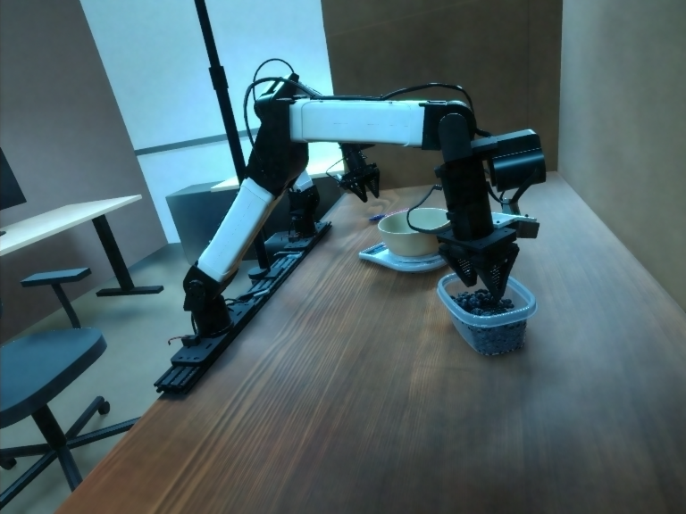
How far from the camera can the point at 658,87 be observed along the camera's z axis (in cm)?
67.5

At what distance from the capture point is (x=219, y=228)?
66.2cm

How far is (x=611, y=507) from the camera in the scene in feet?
1.25

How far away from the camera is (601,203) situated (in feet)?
3.27

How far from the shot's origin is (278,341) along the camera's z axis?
753 millimetres

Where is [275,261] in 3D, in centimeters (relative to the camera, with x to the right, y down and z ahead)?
(-18.4, 1.1, 111.5)

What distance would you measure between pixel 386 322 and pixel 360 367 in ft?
0.42

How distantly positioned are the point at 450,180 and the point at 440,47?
3.612 ft

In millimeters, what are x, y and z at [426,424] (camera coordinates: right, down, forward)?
(104, 209, 510)

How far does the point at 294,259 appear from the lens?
1.09 meters

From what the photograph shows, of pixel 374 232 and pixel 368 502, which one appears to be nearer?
pixel 368 502

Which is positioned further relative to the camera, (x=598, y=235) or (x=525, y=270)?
(x=598, y=235)

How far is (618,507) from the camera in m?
0.38

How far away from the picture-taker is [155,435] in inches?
22.84

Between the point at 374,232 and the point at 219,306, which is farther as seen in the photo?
the point at 374,232

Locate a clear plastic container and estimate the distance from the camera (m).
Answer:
(498, 321), 0.565 m

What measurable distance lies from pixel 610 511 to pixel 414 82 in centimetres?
141.6

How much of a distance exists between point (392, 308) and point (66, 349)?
128.8 centimetres
